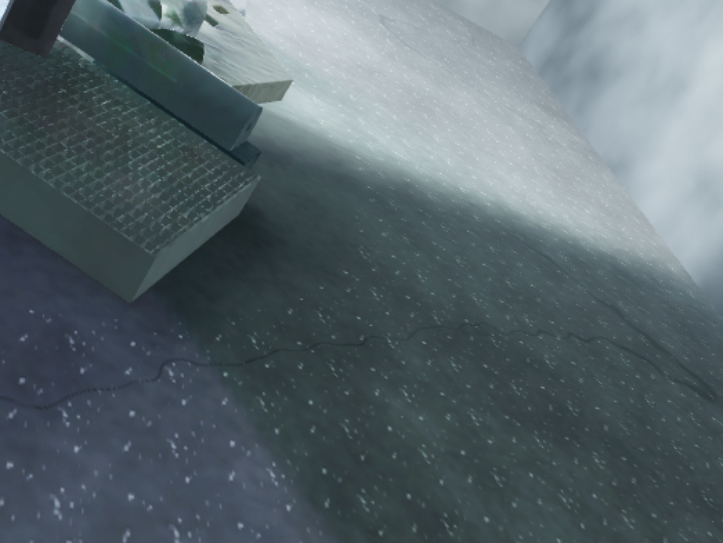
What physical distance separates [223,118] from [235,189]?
0.942 feet

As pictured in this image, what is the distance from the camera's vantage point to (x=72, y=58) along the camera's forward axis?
3.37 m

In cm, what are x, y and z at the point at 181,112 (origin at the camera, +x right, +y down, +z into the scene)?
(-58.6, -51.7, 336.7)

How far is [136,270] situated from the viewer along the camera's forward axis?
8.774 feet

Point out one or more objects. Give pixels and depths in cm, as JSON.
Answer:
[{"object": "long rounded block", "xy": [177, 87], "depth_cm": 334.3}, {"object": "grid-patterned slab", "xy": [85, 149], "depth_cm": 290.1}, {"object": "dark grey hollow block", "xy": [42, 8], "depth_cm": 305.7}]

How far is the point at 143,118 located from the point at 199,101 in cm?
19.6

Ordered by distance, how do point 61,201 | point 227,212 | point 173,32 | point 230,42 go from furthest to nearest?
point 230,42 > point 173,32 > point 227,212 > point 61,201

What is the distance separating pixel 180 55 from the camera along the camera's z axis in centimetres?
336.8

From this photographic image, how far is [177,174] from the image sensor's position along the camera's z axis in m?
3.11

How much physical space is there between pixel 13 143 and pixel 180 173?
52.6cm

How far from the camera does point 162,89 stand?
3357 mm

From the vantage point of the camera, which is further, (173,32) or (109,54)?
(173,32)

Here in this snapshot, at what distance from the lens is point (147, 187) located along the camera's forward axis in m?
2.91

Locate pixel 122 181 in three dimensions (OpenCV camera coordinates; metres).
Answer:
(-0.668, -0.251, 2.893)

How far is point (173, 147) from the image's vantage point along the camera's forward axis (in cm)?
320.3

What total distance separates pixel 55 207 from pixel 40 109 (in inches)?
16.69

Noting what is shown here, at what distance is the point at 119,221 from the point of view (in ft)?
8.84

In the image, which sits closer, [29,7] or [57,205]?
[57,205]
